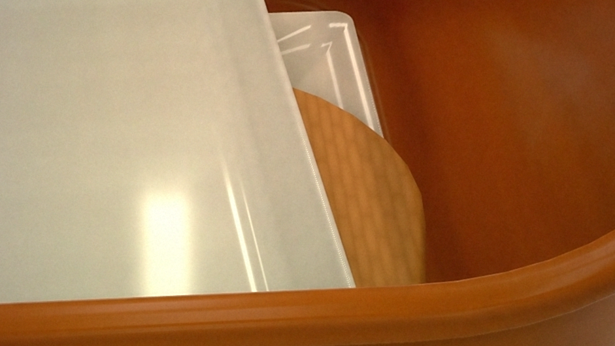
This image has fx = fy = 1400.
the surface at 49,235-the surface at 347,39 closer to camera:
the surface at 49,235
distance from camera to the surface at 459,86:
18.3 inches
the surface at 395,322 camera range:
8.9 inches
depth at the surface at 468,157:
17.8 inches
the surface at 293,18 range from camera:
19.7 inches
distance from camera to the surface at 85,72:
18.0 inches
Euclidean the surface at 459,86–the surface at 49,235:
6.0 inches
